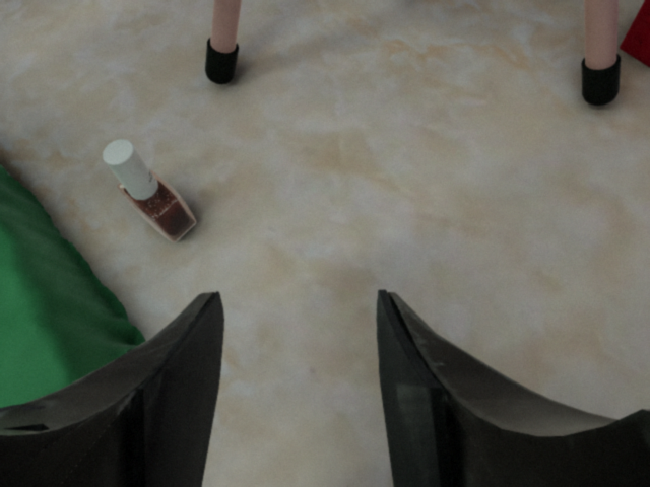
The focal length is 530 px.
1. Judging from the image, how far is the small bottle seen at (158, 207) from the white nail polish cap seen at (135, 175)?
The distance is about 2.3 cm.
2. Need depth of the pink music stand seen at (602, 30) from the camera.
Looks like 27.3 cm.
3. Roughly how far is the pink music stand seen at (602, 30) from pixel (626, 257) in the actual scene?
Close to 11.7 cm.
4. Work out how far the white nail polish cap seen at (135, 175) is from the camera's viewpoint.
It's roughly 26.0 cm from the lens.
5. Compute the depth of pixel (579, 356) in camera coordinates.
Depth: 25.4 cm.
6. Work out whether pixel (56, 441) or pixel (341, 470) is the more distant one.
Pixel (341, 470) is the farther one.
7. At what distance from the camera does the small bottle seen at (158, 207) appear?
Roughly 27.6 cm.
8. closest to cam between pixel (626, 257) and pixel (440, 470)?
It looks like pixel (440, 470) is nearer.
